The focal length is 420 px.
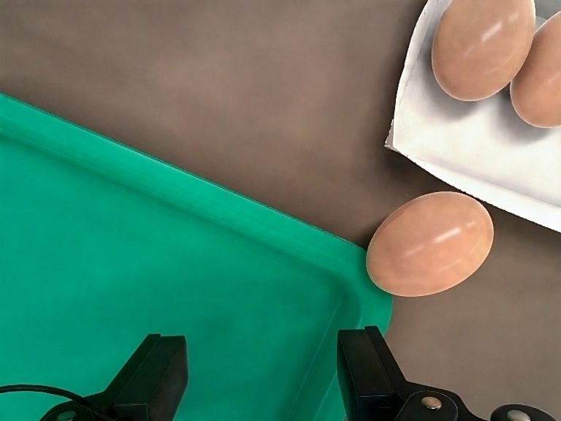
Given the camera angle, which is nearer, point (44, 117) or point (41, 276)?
point (44, 117)

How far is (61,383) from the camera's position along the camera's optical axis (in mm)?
232

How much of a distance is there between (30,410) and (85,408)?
0.545 ft

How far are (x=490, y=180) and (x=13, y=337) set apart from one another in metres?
0.274

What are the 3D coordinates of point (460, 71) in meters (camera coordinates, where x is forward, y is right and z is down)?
(0.186, 0.080, -0.062)

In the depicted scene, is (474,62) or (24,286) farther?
(24,286)

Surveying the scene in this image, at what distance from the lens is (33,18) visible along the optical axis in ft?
0.690

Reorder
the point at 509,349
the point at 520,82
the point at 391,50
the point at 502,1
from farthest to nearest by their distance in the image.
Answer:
the point at 509,349 → the point at 391,50 → the point at 520,82 → the point at 502,1

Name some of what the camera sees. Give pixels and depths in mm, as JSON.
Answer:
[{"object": "brown egg", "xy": [430, 256], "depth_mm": 172}]

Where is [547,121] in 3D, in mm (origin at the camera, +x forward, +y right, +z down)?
(197, 126, -42)

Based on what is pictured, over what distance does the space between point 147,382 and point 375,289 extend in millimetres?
122

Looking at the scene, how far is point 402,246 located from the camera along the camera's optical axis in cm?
17.7

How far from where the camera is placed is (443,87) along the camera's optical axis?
0.199 metres

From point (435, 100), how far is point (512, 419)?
0.549ft

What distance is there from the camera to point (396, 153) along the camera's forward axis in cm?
22.6

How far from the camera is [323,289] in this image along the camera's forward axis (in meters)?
0.230

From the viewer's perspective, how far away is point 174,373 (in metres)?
0.138

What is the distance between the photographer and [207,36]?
0.214 meters
